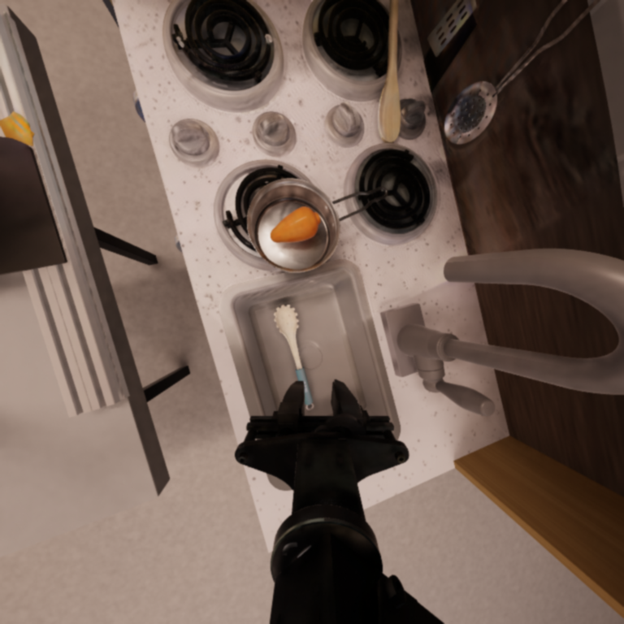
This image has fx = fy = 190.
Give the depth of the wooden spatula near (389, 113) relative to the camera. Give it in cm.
Approx. 25.8 centimeters
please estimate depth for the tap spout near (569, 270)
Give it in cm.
Approx. 8.6 centimeters
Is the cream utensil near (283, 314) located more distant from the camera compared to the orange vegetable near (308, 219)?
Yes
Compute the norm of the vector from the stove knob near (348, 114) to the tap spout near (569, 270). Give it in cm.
Approx. 28.0 centimeters
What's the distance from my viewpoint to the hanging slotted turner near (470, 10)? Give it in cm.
Approx. 20.5 centimeters
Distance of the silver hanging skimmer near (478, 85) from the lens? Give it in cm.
Approx. 21.1 centimeters
